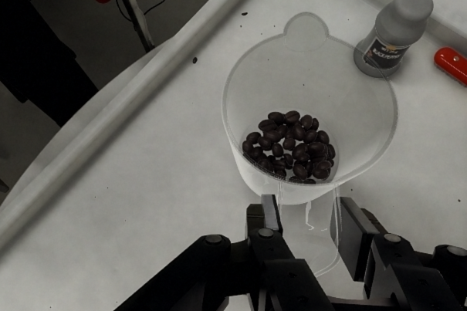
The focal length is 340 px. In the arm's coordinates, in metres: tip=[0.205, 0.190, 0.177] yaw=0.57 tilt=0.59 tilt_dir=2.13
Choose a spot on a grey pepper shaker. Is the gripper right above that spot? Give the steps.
Grey pepper shaker: at (405, 15)
Where the gripper would land: (272, 235)
Error right in the image: about 0.089 m
Error up in the image: about 0.159 m
Image right, in the arm's axes = (cos(yaw), sin(yaw)) = (cos(0.57), sin(0.57)) = (0.842, 0.540)
Image up, in the arm's axes = (-sin(yaw), cos(yaw)) = (-0.540, 0.842)
Move = error right * image right + error up * image up = 0.089 * (0.842, 0.540) + 0.159 * (-0.540, 0.842) = (-0.011, 0.182) m
Goal = tip + move = (0.205, 0.190) + (-0.011, 0.182) = (0.194, 0.372) m
Distance to move = sqrt((-0.011)^2 + 0.182^2) = 0.182 m
Lined up (within 0.02 m)? 0.182 >= 0.02, so no
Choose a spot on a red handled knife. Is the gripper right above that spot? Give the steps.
Red handled knife: at (458, 62)
Where the gripper would land: (272, 235)
Error right in the image: about 0.162 m
Error up in the image: about 0.159 m
Image right, in the arm's axes = (cos(yaw), sin(yaw)) = (cos(0.57), sin(0.57)) = (0.842, 0.540)
Image up, in the arm's axes = (-sin(yaw), cos(yaw)) = (-0.540, 0.842)
Move = error right * image right + error up * image up = 0.162 * (0.842, 0.540) + 0.159 * (-0.540, 0.842) = (0.051, 0.221) m
Goal = tip + move = (0.205, 0.190) + (0.051, 0.221) = (0.256, 0.411) m
Distance to move = sqrt(0.051^2 + 0.221^2) = 0.227 m
Lined up (within 0.02 m)? 0.227 >= 0.02, so no
